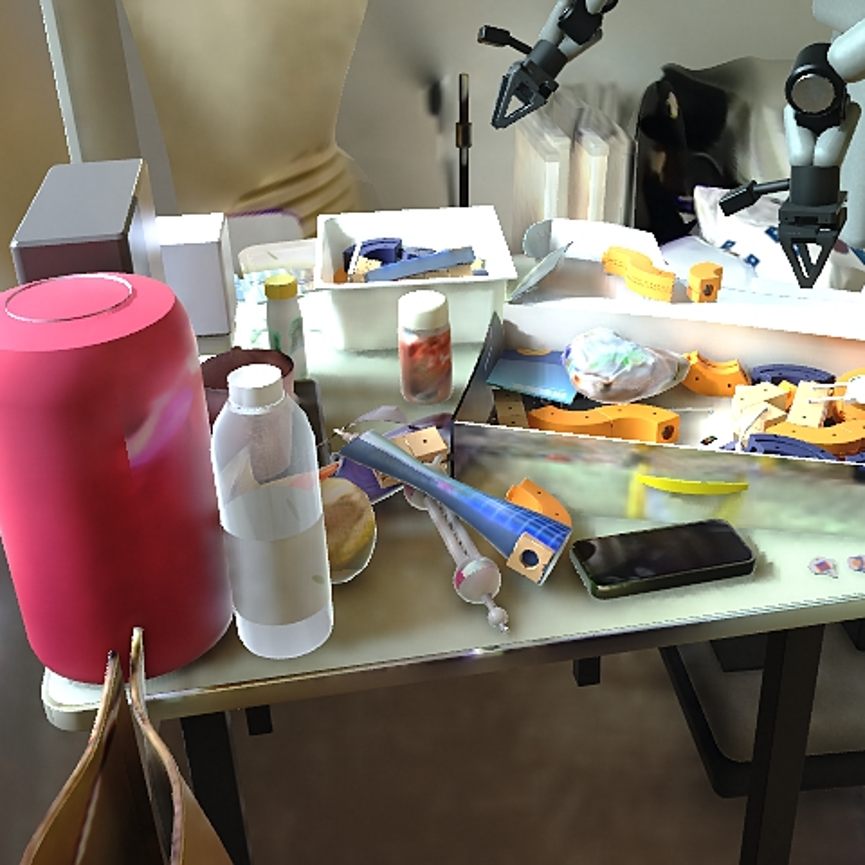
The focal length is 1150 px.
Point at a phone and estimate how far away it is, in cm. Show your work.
Pixel: (671, 555)
Edges: (578, 572), (747, 545)
Span in pixels = √((747 - 578)² + (572 - 545)²) = 171 px
True span ≈ 16.9 cm
Distance = focal length · true span / span in pixels = 1150 · 16.9 / 171 = 113.7 cm
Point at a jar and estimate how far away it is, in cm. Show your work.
Pixel: (418, 348)
Edges: (400, 364), (451, 364)
Span in pixels = 451 - 400 = 51 px
True span ≈ 6.3 cm
Distance = focal length · true span / span in pixels = 1150 · 6.3 / 51 = 142.1 cm
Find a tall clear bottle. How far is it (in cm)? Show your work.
Pixel: (267, 530)
Edges: (221, 533), (324, 518)
Span in pixels = √((324 - 221)² + (533 - 518)²) = 104 px
True span ≈ 8.6 cm
Distance = focal length · true span / span in pixels = 1150 · 8.6 / 104 = 95.1 cm
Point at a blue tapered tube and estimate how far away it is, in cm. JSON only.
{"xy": [541, 534], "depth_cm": 105.5}
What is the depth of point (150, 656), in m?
0.97
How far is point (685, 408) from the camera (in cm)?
139.1
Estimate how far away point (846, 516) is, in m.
1.14
